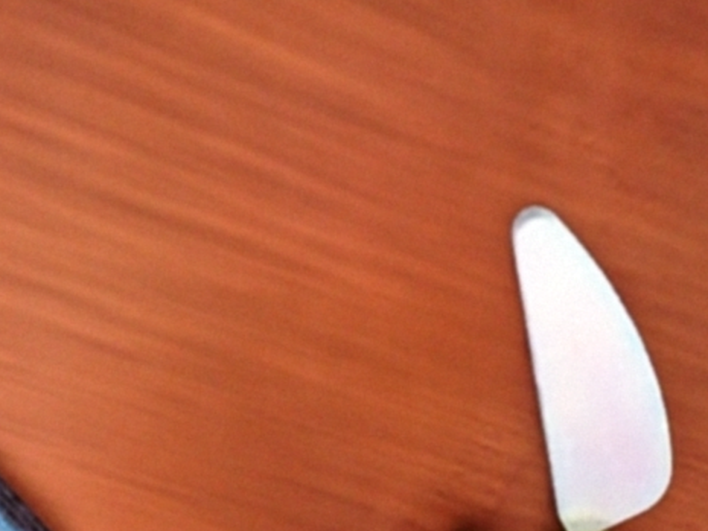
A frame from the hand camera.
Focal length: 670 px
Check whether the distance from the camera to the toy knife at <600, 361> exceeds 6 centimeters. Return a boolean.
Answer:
True
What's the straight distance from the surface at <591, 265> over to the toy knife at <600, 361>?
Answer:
Looks like 2.1 centimeters.
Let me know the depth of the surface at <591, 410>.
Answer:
I'd say 13.6 centimeters.
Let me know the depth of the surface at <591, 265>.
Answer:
That's 12.9 centimeters.
